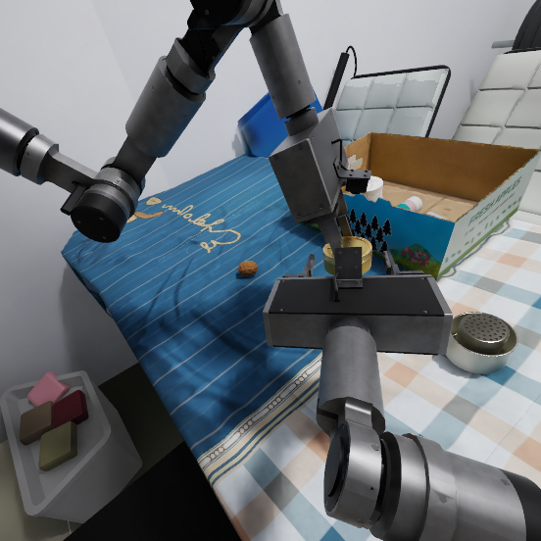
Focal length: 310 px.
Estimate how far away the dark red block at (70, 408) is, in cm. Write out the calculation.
Actual size ≈ 12.1 cm
Opposite edges: (52, 411), (87, 406)
Size in the image = √((87 − 52)² + (411 − 406)²) = 35 px
Distance from the camera = focal length × actual size / size in the image = 310 × 12.1 / 35 = 107.2 cm
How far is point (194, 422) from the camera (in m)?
0.457
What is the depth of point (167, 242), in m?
0.853
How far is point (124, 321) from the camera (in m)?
0.659
